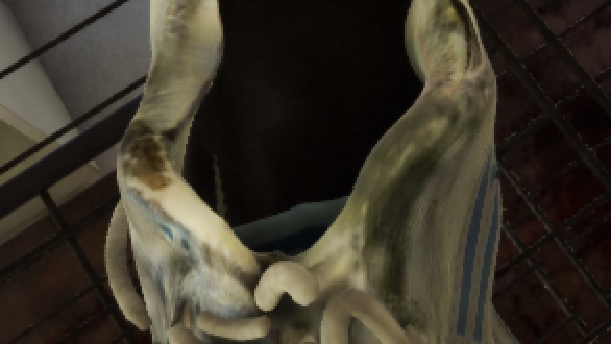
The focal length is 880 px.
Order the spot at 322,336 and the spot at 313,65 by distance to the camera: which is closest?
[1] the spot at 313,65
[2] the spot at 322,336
2
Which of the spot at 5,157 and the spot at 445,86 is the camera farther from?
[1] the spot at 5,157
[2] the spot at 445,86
1
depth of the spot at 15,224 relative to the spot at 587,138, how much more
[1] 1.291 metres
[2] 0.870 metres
2
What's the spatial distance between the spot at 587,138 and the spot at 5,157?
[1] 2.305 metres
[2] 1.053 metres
2
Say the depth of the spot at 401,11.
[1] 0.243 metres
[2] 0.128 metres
1
